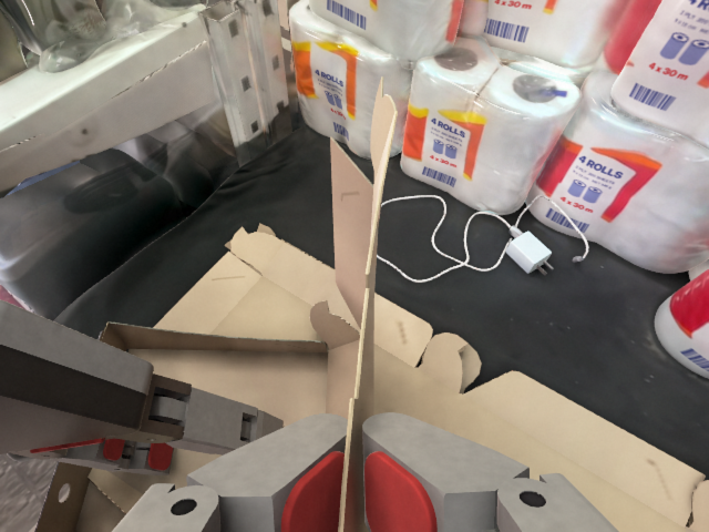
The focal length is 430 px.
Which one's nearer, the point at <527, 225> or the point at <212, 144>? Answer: the point at <527, 225>
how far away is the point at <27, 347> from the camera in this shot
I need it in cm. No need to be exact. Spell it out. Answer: twenty centimetres
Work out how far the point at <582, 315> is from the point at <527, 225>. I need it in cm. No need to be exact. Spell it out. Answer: fifteen centimetres
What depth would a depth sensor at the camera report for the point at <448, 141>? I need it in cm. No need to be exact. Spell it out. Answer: fifty-seven centimetres
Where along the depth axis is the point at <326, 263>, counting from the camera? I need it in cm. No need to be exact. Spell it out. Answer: fifty-nine centimetres
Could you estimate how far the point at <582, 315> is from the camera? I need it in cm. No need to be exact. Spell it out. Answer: fifty-four centimetres
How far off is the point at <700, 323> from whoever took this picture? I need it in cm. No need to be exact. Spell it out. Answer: forty-six centimetres
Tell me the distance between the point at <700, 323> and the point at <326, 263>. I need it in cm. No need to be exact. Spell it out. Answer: forty-four centimetres
